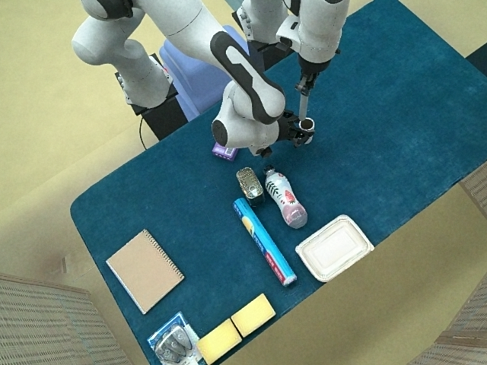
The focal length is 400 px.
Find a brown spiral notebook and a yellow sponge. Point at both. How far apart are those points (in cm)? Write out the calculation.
Brown spiral notebook: pixel (133, 266), depth ≈ 123.2 cm
Yellow sponge: pixel (208, 347), depth ≈ 110.9 cm
Offset across the image ≈ 31.7 cm
Depth offset = 123.2 − 110.9 = 12.3 cm
Total distance = √(offset across the image² + depth offset²) = √(31.7² + 12.3²) = 34.0 cm
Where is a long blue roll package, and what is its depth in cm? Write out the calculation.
Pixel: (257, 228)
Opposite edges: (235, 200), (291, 283)
Span in the image = √((291 − 235)² + (283 − 200)²) = 100 px
Physical span ≈ 29.9 cm
Distance = focal length × physical span / span in the image = 400 × 29.9 / 100 = 119.6 cm
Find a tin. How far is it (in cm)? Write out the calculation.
Pixel: (253, 202)
Opposite edges: (242, 169), (260, 204)
Span in the image = √((260 − 242)² + (204 − 169)²) = 39 px
Physical span ≈ 12.6 cm
Distance = focal length × physical span / span in the image = 400 × 12.6 / 39 = 129.2 cm
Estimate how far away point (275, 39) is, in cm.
146.2
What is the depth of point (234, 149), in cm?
131.4
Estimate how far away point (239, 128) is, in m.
1.018
